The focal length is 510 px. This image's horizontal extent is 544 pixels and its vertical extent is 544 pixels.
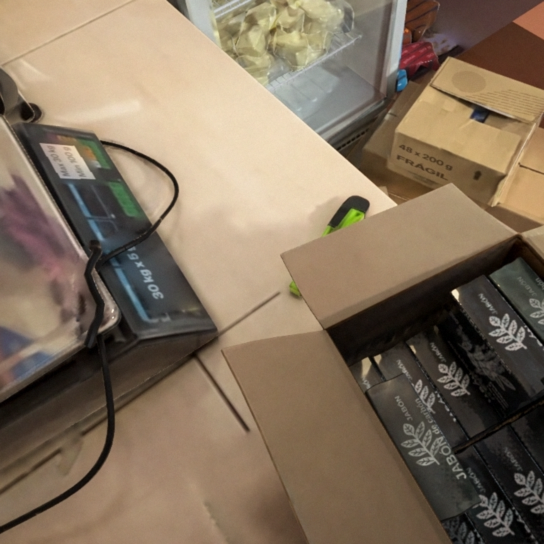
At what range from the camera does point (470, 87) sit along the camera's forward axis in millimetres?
1330

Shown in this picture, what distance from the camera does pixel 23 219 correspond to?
1.715 feet

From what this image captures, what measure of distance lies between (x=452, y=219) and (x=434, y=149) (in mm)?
861

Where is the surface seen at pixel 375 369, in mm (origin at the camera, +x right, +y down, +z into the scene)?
(94, 89, 467)

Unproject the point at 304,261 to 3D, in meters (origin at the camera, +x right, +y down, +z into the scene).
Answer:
(0.029, -0.010, 0.459)

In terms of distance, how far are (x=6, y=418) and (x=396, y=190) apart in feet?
4.054

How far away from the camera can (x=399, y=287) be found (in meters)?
0.419

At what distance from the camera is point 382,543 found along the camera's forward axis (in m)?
0.309

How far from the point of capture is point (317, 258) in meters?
0.458

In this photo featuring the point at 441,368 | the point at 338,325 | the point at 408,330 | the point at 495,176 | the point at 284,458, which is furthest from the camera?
the point at 495,176

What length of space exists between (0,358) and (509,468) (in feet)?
1.444

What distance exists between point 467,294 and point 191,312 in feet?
0.911

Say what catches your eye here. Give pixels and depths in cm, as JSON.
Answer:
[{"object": "brown box", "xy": [460, 110], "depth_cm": 130.0}, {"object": "black soap bar", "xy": [478, 329], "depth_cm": 41.1}]

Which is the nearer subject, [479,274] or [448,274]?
[448,274]

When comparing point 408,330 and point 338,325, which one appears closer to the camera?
point 338,325

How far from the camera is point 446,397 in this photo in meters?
0.449

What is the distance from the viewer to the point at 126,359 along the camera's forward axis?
486mm

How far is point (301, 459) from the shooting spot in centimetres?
32.3
